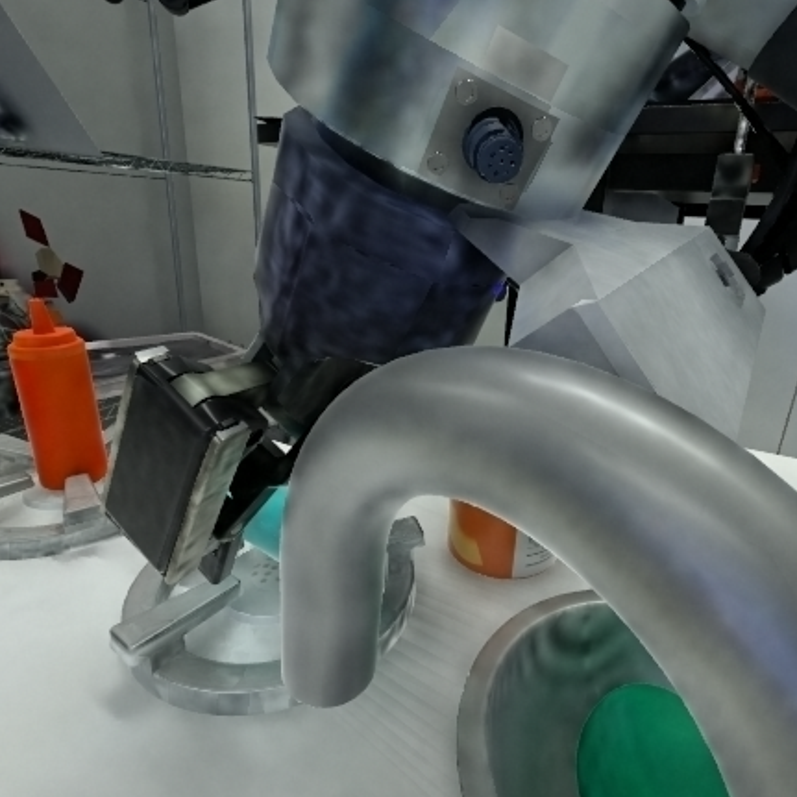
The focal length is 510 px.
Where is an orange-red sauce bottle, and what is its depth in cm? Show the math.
Pixel: (52, 422)
Edge pixels: (37, 299), (72, 475)
Span in the image = √((72 − 37)² + (475 − 299)²) = 179 px
True span ≈ 10.2 cm
Depth = focal length × true span / span in the image = 510 × 10.2 / 179 = 29.1 cm
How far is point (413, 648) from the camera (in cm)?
22.4
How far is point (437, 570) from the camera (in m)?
0.273
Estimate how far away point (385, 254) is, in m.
0.122
